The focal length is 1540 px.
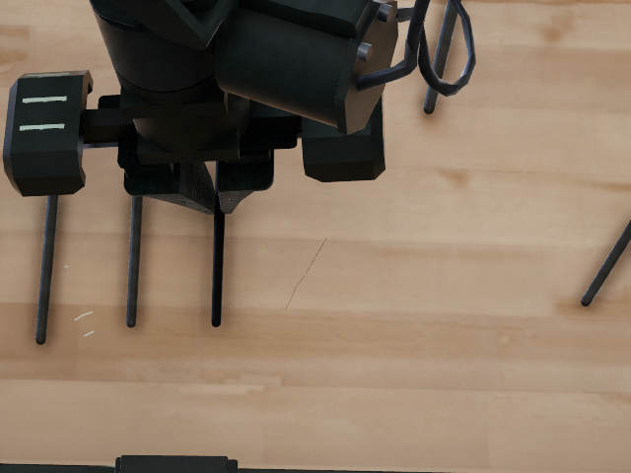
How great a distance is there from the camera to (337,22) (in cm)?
62.0

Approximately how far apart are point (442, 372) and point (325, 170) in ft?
0.462

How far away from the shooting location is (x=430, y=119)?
35.19 inches

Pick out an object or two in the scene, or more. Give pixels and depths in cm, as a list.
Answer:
- thin dark makeup brush (595, 287): 84.4 cm

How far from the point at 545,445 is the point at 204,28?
1.029 feet

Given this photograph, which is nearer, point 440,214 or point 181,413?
point 181,413

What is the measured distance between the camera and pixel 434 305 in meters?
0.837

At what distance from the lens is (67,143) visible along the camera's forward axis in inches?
29.52

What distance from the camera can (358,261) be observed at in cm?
84.6

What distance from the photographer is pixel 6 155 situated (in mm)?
754

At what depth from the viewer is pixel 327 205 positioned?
86.1 cm

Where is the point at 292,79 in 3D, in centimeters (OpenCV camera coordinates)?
(-1.0, -6.5, 63.7)

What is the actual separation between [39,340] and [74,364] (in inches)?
0.85

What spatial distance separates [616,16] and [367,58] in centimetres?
36.0

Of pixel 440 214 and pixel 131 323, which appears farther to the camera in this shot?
pixel 440 214

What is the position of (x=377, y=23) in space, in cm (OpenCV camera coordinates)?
(2.5, -8.8, 63.7)

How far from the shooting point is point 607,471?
0.801 metres

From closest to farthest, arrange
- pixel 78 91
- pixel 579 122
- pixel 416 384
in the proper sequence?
pixel 78 91, pixel 416 384, pixel 579 122
